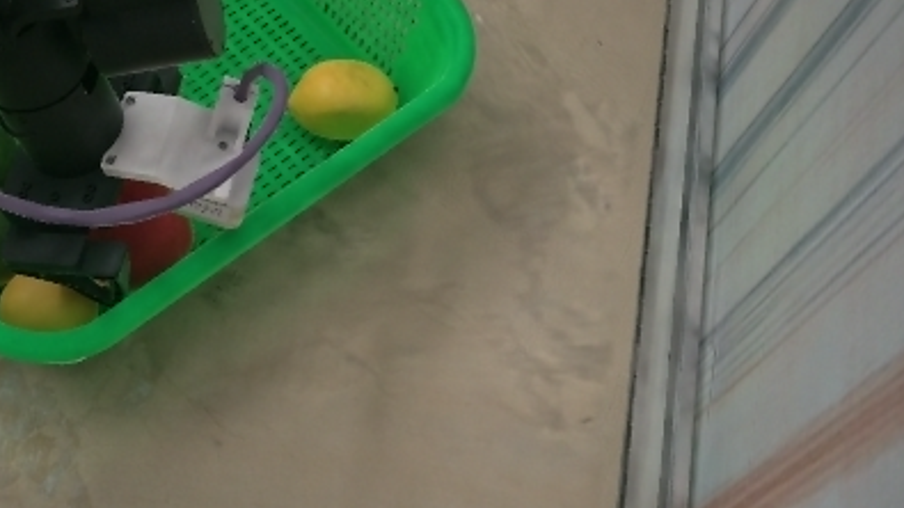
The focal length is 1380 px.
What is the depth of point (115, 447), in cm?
80.8
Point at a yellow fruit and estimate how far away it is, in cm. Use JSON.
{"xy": [342, 108], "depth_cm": 87.8}
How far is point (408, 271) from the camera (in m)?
0.888
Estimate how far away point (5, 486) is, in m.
0.789
